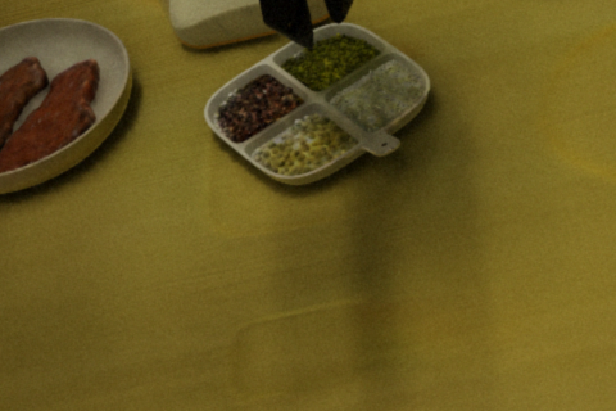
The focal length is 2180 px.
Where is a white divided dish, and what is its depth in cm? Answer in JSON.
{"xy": [376, 141], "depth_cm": 174.7}
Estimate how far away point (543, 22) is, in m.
1.859
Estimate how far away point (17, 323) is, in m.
1.700
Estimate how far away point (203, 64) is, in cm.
190.6
